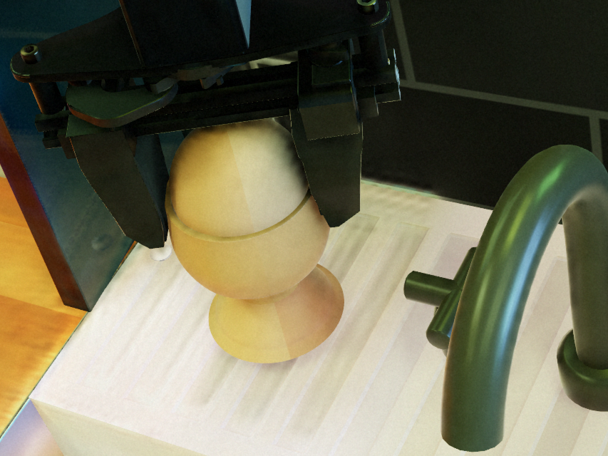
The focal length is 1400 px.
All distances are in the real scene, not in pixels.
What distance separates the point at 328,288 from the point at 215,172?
72 millimetres

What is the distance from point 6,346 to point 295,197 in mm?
129

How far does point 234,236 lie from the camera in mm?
390

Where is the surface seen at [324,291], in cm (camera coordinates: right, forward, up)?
(0.6, 43.6, -2.0)

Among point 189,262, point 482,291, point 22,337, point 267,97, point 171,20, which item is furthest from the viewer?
point 22,337

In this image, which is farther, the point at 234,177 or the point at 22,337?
the point at 22,337

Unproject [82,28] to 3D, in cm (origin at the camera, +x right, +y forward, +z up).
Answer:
(-6.0, 37.8, 5.4)

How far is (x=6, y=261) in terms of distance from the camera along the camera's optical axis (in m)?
0.490

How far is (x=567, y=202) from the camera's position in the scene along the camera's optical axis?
31.1 cm

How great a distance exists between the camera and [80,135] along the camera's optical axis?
0.377 metres

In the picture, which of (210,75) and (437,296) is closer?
(210,75)

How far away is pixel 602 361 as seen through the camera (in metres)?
0.385

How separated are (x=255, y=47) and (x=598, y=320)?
0.116m

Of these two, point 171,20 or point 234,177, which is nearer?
point 171,20

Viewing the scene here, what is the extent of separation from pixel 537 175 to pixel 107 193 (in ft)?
0.443

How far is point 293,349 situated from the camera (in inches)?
16.85

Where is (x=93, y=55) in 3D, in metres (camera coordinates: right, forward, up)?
(-0.056, 0.369, 0.045)

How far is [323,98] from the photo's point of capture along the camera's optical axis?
0.365 metres

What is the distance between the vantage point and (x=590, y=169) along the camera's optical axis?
12.74 inches

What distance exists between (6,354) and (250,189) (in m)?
0.125

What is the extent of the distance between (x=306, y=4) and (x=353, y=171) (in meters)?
0.048

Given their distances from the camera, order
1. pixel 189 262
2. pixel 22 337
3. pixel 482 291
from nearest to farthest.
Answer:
pixel 482 291
pixel 189 262
pixel 22 337

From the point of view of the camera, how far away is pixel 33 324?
18.38 inches
